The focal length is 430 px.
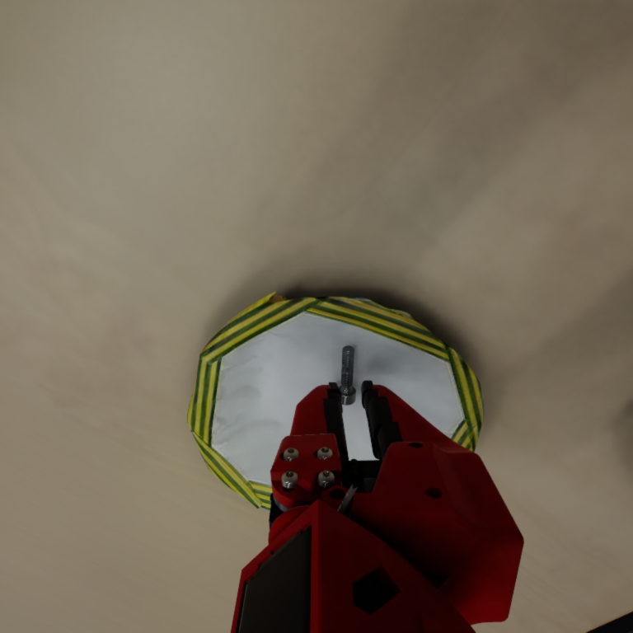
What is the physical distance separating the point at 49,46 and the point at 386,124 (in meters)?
0.14

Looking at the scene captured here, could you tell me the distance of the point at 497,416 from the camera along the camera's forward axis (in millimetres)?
233

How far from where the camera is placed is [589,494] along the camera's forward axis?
0.827ft

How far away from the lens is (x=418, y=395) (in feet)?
0.70

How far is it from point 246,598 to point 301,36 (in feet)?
0.60

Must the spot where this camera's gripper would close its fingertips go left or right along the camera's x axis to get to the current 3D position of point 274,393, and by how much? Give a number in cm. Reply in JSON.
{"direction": "left", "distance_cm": 2.8}

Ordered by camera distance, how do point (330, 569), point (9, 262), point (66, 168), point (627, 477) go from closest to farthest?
point (330, 569) → point (66, 168) → point (9, 262) → point (627, 477)

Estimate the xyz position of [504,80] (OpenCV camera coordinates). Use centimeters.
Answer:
(7.2, -9.0, 16.2)

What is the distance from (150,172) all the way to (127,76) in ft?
0.12

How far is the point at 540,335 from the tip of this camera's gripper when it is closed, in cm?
10.7

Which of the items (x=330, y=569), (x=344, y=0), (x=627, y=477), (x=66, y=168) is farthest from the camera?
(x=627, y=477)

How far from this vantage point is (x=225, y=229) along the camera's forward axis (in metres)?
0.20

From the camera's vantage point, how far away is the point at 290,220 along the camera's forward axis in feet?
0.64

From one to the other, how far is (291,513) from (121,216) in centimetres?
16.0

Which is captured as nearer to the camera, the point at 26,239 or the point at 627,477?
the point at 26,239

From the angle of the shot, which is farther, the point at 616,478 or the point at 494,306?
the point at 616,478

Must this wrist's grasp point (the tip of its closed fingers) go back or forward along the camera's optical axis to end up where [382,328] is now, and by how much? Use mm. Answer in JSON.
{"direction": "back", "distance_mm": 19}

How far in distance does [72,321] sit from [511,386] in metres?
0.24

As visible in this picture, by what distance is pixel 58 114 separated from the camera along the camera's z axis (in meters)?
0.18

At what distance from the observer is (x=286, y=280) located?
20.7 cm

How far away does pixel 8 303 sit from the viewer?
0.747 feet

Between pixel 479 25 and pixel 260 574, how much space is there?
0.19m

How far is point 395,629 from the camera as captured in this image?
80 millimetres

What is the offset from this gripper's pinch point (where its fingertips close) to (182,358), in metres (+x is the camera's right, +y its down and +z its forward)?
(-0.079, -0.012, 0.028)

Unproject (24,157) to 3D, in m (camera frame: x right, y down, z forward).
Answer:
(-0.132, -0.072, 0.192)

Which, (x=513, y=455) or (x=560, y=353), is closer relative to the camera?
(x=560, y=353)

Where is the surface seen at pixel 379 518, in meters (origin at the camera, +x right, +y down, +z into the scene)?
(0.015, 0.049, 0.103)
